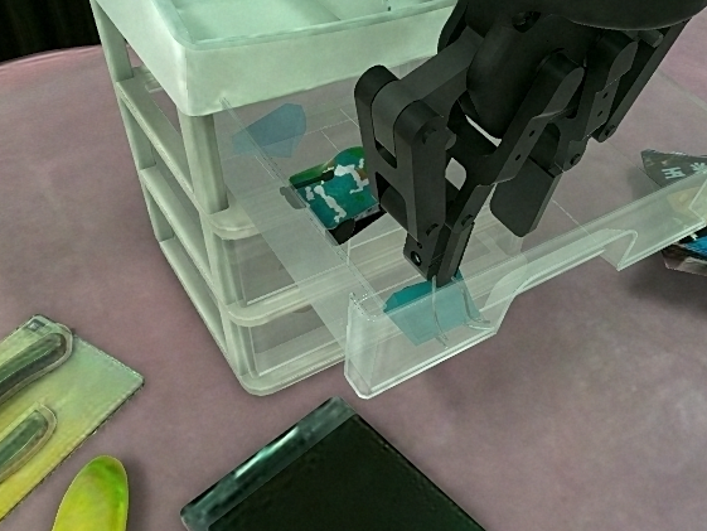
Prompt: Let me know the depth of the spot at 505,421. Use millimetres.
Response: 401

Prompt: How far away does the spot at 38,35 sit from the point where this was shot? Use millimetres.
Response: 976

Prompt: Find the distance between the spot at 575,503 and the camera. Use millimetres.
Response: 364

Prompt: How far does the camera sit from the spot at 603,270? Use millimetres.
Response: 490

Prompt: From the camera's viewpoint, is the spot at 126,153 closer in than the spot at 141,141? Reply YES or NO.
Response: NO

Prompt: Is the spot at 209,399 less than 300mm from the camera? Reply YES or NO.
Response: NO

